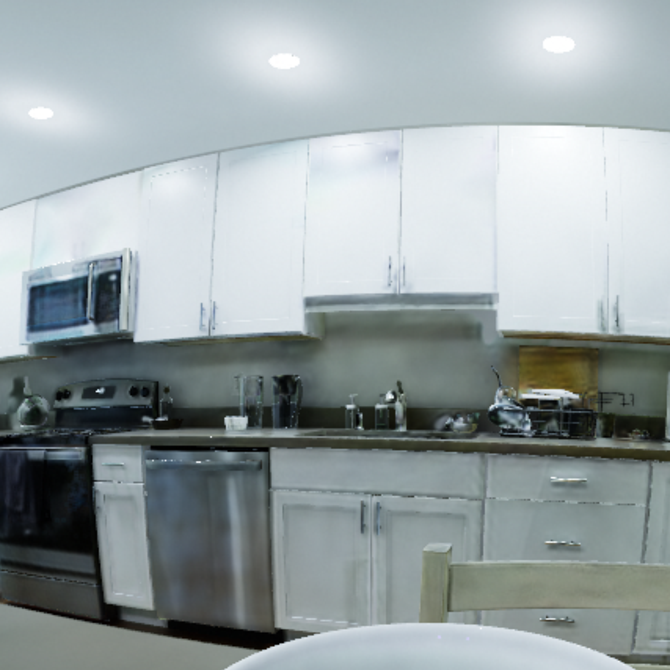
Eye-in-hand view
Next: pixel column 451, row 587 or pixel column 377, row 669, which is closer to the camera?
Options: pixel column 451, row 587 | pixel column 377, row 669
pixel column 377, row 669

Which of the chair at column 562, row 586 or pixel column 495, row 651 is the shorter distance from the camera?
Options: the chair at column 562, row 586 | pixel column 495, row 651
pixel column 495, row 651

What's the depth to pixel column 90, row 658?
Options: 88.8 centimetres | 34.0 centimetres | 55.0 centimetres | 21.1 centimetres
34.0 centimetres

If I drew a straight line from pixel column 589, row 589 to the chair at column 562, row 586, how long would it be?
Options: 1.5 centimetres | 2.7 centimetres
2.7 centimetres

Checking: how far is pixel column 29, row 628 from my camera right now?
Options: 25.7 centimetres | 38.7 centimetres
38.7 centimetres

Estimate the distance between the camera and pixel column 589, row 589.
Options: 22.8 centimetres | 49.1 centimetres
49.1 centimetres

How far apart, point to point, are pixel column 451, row 587 and pixel column 495, row 651?
Options: 29.9 centimetres | 11.1 centimetres | 18.2 centimetres
29.9 centimetres

